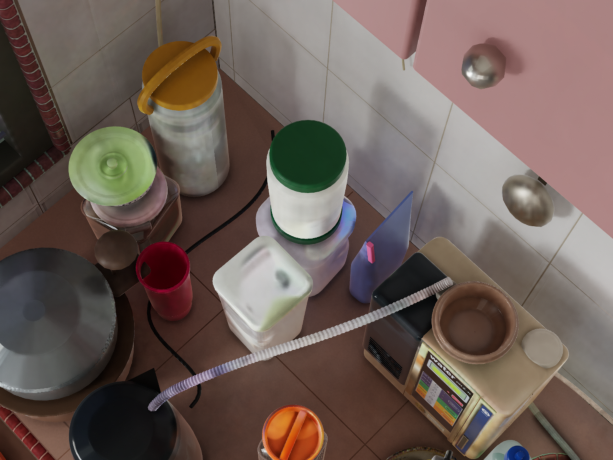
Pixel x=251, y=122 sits 6 feet from the camera.
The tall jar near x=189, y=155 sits 5 feet from the camera.
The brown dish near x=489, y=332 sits 4 feet from the camera.
